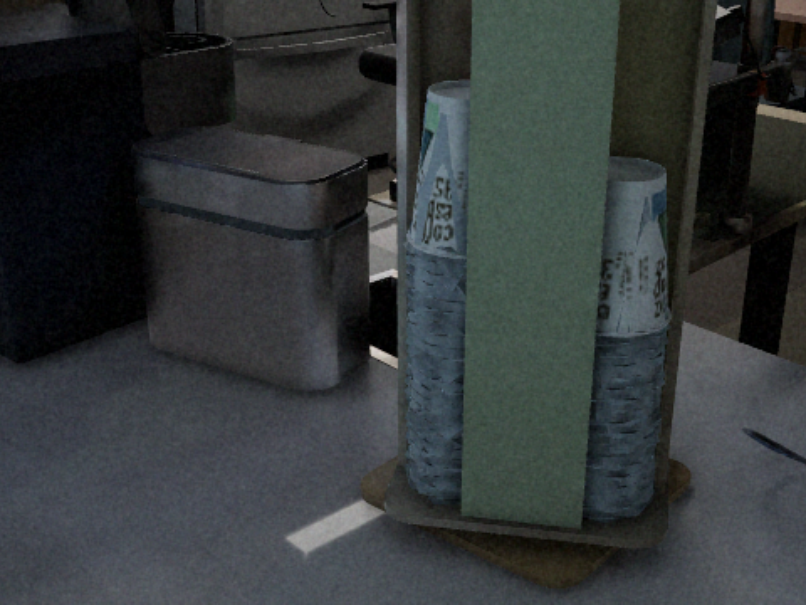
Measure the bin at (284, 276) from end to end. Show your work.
Physical size: about 25.3 cm
Edges: (249, 133), (252, 376)
Size in the image = sqrt((252 - 249)^2 + (376 - 133)^2) = 243 px
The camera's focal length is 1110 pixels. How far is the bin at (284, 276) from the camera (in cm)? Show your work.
Depth = focal length * physical size / size in the image = 1110 * 25.3 / 243 = 115.6 cm
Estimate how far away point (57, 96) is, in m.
1.11
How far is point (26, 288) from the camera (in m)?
1.14
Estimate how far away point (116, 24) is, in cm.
118.5
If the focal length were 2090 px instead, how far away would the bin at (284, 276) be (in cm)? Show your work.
Depth = focal length * physical size / size in the image = 2090 * 25.3 / 243 = 217.6 cm
